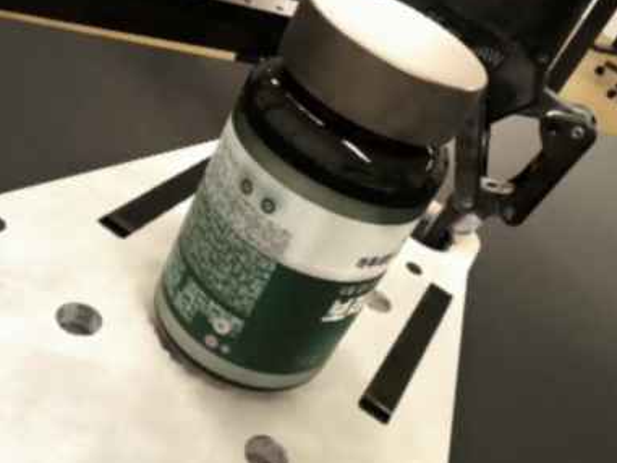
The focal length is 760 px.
Tell me the distance from the viewpoint to pixel x=60, y=204. Give it in mm. About 271 mm.
Tell me the distance from the viewpoint to the dark pill bottle at x=253, y=313. Give it in mm. About 218 mm.
Tell me the distance from the viewpoint to pixel x=21, y=122. Give it in mm. About 334 mm.
Tell me the distance from the viewpoint to pixel x=360, y=334. Give it in mm. About 287 mm.
Tell me the distance from the viewpoint to pixel x=612, y=339. Give it in mm. About 412 mm.
Tell me the distance from the viewpoint to pixel x=467, y=394. Give it in mm. About 321 mm.
